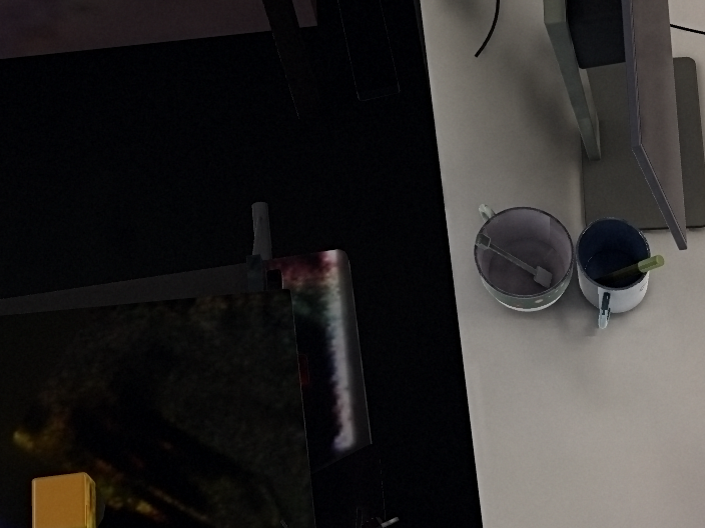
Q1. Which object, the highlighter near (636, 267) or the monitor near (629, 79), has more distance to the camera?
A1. highlighter

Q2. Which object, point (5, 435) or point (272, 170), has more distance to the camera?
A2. point (272, 170)

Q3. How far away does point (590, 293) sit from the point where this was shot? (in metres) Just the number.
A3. 2.34

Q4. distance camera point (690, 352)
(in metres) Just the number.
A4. 2.33

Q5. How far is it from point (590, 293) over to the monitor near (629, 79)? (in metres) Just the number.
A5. 0.45

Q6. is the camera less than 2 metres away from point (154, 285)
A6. nope

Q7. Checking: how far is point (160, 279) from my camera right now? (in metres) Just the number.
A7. 2.55

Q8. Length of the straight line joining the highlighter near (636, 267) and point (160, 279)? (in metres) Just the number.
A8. 0.71

